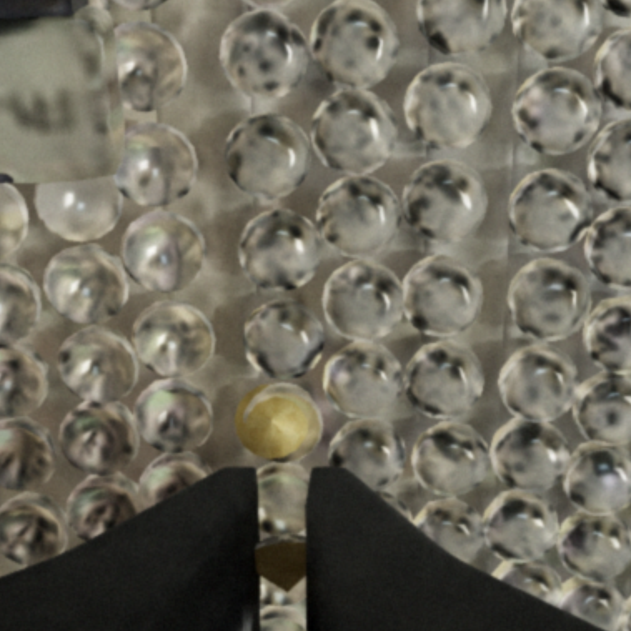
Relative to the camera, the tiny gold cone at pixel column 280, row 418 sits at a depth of 99 mm.
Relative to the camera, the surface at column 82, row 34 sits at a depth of 82 mm.
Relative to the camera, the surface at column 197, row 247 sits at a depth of 95 mm.
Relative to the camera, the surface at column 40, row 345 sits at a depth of 102 mm.
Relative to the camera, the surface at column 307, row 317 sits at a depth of 96 mm.
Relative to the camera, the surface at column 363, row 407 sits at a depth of 98 mm.
